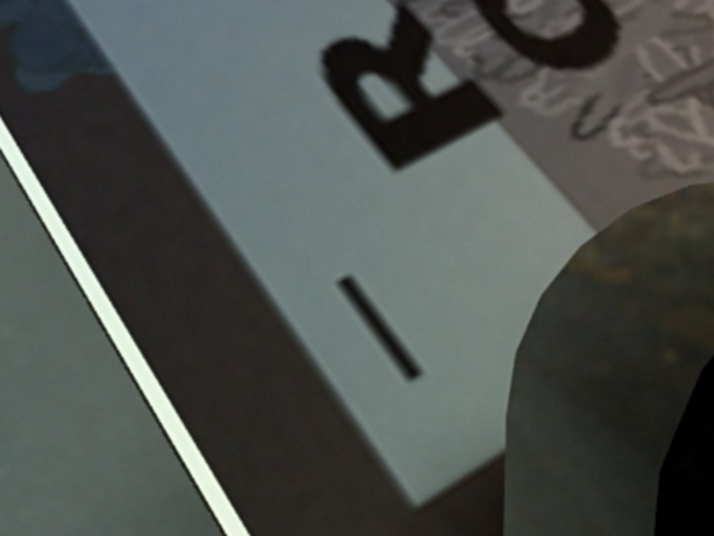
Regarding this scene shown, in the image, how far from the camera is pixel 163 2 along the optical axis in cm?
14.7

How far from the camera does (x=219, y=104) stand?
13.8 cm

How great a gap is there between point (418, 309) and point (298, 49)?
1.63 inches

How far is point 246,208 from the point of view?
13.0 centimetres

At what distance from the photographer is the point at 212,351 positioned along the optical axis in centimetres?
12.0

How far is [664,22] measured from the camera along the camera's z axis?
14.5 cm

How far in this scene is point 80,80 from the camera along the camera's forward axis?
140mm

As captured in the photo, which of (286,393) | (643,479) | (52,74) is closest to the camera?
(643,479)

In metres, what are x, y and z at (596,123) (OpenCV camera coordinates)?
(0.030, -0.018, 0.137)

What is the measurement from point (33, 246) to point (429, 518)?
18.0 cm

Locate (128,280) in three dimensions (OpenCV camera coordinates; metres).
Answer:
(-0.026, 0.001, 0.125)

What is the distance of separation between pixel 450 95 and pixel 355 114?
0.013 meters

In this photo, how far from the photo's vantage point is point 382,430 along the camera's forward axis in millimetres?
115

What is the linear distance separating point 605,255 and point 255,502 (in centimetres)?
8.7

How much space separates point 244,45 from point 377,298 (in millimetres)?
42

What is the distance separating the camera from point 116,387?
249mm

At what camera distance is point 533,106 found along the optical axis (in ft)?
0.452

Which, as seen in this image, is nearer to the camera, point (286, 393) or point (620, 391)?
point (620, 391)

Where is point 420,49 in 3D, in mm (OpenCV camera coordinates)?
(8, -29, 143)

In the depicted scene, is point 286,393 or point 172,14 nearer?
point 286,393

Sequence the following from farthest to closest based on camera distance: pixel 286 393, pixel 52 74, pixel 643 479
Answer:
pixel 52 74, pixel 286 393, pixel 643 479
